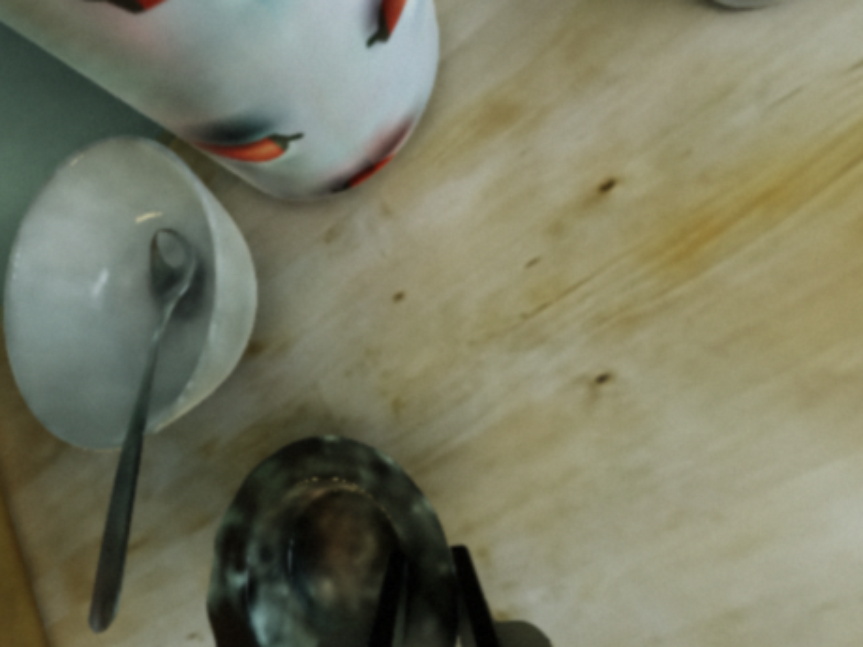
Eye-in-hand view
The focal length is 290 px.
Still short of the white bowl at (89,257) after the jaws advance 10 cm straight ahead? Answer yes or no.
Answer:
no
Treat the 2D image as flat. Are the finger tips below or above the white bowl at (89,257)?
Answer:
below
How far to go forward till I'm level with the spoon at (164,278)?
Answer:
roughly 7.0 cm
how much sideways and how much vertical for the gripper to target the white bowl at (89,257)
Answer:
left 19.8 cm; up 13.3 cm
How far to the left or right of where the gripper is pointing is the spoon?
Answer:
left 16.1 cm
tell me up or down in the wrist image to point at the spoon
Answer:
up
